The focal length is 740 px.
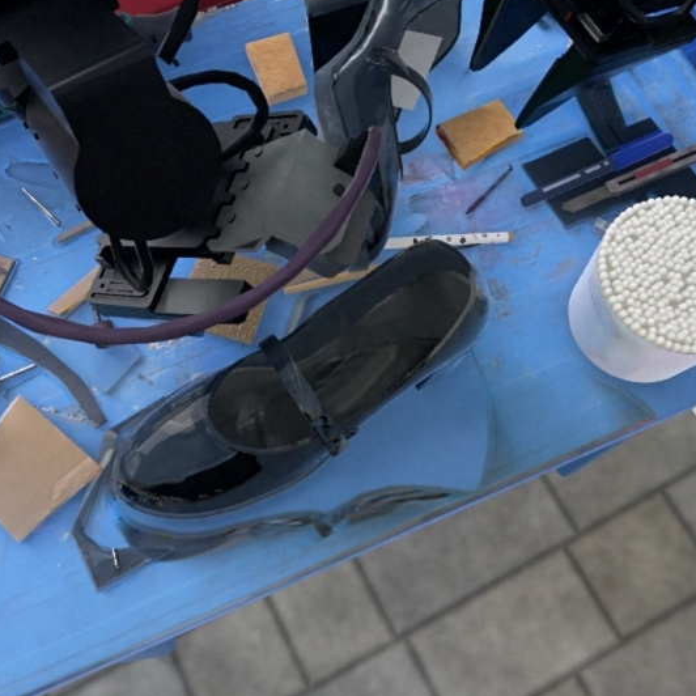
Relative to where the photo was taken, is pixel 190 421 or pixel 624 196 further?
pixel 624 196

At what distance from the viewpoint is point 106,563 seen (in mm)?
439

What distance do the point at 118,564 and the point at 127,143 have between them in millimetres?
277

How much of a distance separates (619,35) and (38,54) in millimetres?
344

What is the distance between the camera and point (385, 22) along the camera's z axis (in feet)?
1.652

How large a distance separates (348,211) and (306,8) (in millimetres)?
313

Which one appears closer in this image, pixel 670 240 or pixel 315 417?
pixel 315 417

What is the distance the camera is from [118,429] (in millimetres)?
467

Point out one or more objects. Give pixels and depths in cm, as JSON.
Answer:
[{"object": "black shoe", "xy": [223, 417], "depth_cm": 46.3}, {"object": "tan-orange block", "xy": [288, 76], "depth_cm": 55.9}]

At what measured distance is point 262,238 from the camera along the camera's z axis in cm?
33.5

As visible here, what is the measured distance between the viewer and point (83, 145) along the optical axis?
246 mm

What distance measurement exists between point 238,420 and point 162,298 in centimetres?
10.7

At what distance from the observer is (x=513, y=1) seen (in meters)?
0.484

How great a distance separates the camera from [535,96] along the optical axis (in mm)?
485

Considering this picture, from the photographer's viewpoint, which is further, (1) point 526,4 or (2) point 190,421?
(1) point 526,4

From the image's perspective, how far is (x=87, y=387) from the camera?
0.475 meters

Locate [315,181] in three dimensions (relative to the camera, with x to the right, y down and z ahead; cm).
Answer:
(-1.5, -7.7, 34.3)

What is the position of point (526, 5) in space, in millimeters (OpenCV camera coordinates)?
(118, -227, 495)
